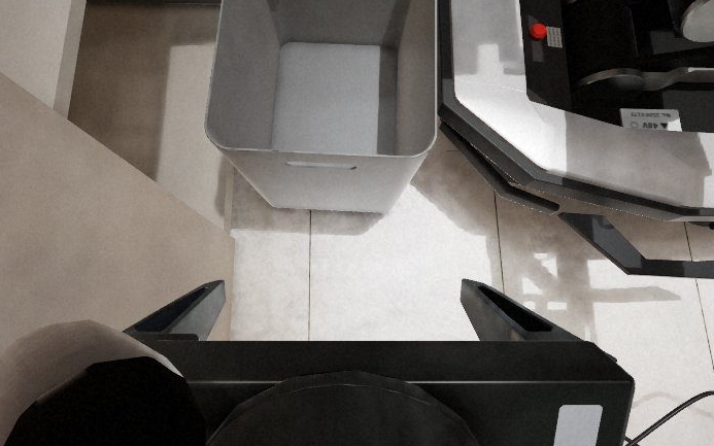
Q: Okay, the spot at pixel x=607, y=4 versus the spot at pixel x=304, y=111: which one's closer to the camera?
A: The spot at pixel x=607, y=4
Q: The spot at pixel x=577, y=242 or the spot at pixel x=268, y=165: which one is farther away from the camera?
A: The spot at pixel x=577, y=242
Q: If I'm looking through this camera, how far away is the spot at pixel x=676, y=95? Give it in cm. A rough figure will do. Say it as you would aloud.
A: Fifty-eight centimetres
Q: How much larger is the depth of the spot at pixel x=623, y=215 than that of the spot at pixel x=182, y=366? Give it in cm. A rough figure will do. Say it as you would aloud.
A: Sixty-six centimetres
